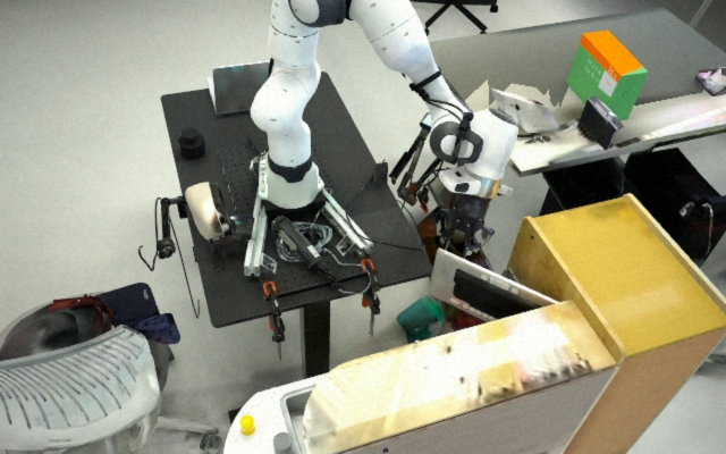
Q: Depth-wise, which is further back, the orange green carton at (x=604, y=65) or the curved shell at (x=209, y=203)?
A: The orange green carton.
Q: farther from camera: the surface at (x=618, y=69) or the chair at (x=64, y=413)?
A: The surface at (x=618, y=69).
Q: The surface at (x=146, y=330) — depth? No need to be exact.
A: 1.7 metres.
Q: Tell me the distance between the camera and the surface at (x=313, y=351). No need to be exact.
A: 1.9 metres.
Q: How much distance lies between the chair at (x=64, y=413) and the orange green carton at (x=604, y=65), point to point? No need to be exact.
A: 1.9 metres.
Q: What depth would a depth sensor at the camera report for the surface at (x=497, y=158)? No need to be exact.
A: 1.3 metres.
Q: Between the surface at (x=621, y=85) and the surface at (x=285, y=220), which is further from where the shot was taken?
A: The surface at (x=621, y=85).
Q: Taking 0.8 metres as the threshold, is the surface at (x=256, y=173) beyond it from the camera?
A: Yep.
